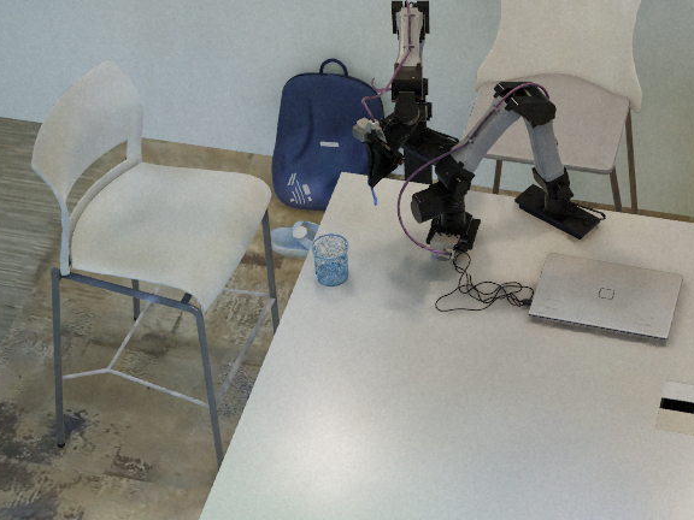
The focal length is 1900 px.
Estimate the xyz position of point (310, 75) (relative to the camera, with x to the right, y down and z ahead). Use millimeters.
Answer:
(-120, -602, 6194)

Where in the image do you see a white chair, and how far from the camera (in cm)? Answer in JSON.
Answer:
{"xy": [107, 234], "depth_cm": 525.1}

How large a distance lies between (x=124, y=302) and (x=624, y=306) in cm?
211.8

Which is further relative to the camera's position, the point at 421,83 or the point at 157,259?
the point at 157,259

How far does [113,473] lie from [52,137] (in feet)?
3.542

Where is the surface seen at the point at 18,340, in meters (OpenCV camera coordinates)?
(-1.025, 0.250, 5.957)

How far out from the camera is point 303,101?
621.6 cm

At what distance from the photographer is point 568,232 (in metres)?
4.648

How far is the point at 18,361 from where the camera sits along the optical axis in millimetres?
5888

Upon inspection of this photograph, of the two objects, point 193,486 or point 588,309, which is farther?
point 193,486

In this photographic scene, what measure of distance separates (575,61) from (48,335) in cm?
184.0

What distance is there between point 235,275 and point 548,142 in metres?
1.877

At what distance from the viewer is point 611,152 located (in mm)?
5321

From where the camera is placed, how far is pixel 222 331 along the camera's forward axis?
19.498 ft

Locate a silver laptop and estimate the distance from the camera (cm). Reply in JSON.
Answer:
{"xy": [589, 288], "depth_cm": 447.6}

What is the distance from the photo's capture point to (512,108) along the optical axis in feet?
14.191

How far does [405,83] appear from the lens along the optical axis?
4448mm

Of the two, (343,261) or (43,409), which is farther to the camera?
(43,409)

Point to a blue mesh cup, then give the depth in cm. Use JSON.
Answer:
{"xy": [337, 271], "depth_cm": 452.4}

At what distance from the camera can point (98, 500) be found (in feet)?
17.945
